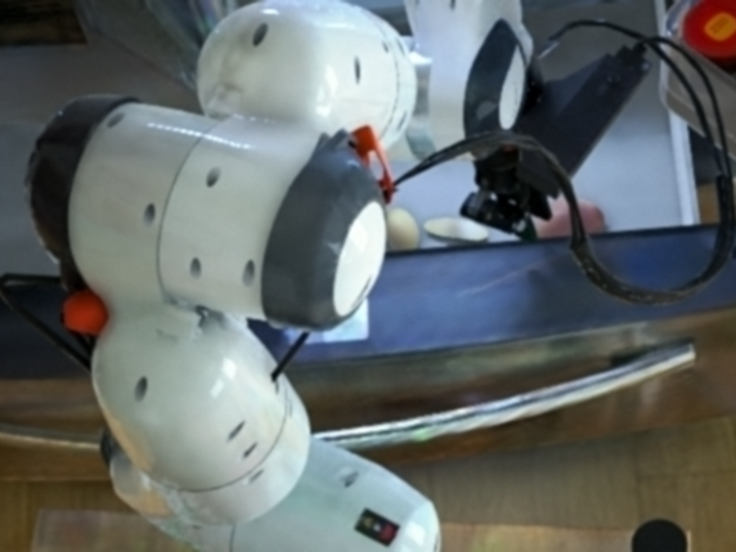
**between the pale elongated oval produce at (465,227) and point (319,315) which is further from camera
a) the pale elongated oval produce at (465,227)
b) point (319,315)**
a

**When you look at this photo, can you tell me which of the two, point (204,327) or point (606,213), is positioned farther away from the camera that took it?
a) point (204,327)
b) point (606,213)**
b

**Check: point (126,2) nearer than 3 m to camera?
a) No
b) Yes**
b

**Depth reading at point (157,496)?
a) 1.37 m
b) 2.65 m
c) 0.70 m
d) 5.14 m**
a

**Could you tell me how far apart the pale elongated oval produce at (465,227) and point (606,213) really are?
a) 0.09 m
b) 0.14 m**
b

